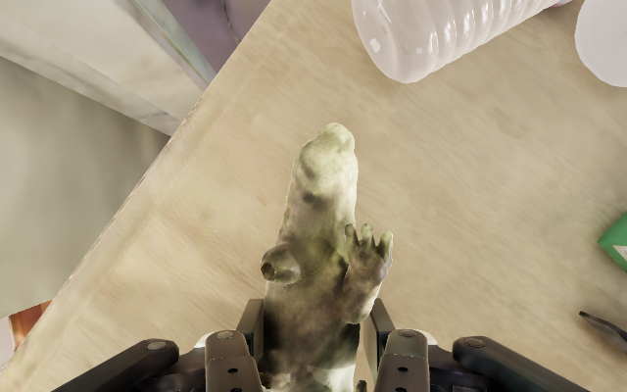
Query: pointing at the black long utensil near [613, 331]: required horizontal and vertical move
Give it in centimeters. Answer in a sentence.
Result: Adjust 15.0 cm to the right and 1.7 cm down.
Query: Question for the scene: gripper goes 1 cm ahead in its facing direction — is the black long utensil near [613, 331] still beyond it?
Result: yes
